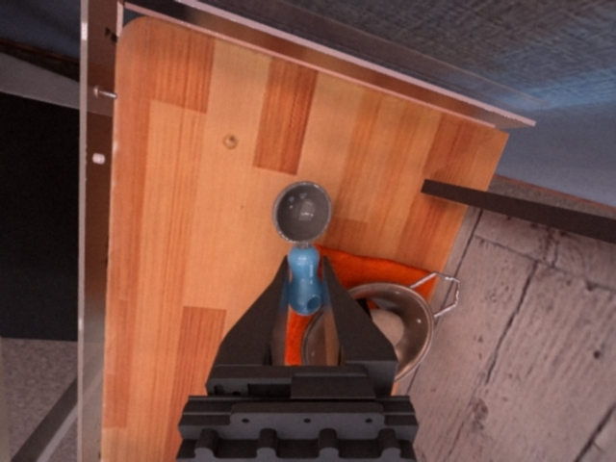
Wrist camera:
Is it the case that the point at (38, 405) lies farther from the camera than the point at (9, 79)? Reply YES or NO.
YES

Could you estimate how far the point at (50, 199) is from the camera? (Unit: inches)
19

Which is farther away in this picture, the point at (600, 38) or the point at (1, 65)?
point at (1, 65)

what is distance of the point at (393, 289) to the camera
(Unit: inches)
7

